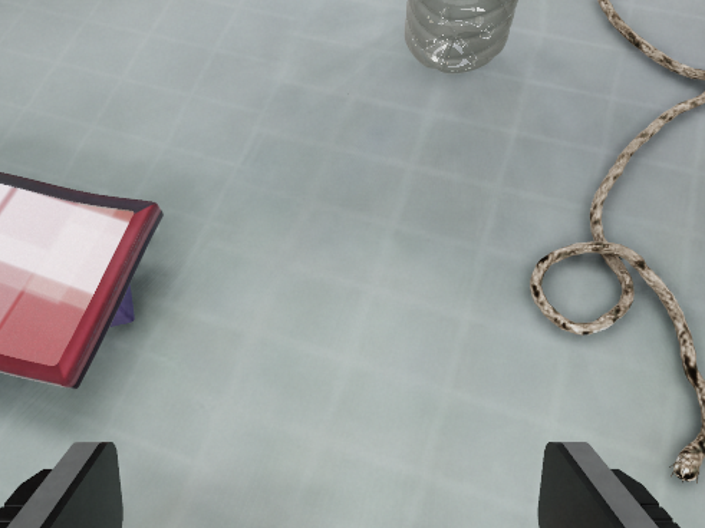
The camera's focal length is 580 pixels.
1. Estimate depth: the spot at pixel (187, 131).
Somewhere near 33.6 cm.
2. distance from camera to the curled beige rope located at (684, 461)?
It's 24.3 cm away.
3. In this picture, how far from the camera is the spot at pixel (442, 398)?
Around 26.3 cm.
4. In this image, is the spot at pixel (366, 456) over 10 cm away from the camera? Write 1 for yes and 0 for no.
1
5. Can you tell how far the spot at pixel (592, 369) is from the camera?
Close to 26.8 cm.
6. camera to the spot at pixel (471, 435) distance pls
Looks like 25.6 cm.
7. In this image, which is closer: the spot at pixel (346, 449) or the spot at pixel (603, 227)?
The spot at pixel (346, 449) is in front.
